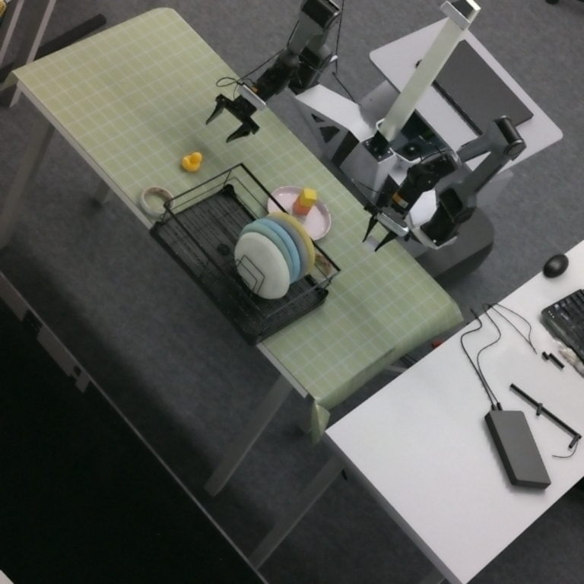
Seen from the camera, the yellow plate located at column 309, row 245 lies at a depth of 13.7 feet.
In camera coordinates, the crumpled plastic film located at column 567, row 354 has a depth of 14.9 feet.
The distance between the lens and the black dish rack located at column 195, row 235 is 14.0 feet.
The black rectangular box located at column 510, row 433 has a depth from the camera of 14.0 feet.
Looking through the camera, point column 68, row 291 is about 16.2 feet away.
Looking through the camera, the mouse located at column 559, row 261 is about 15.4 feet away.
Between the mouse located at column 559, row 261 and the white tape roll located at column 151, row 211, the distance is 4.0 feet.
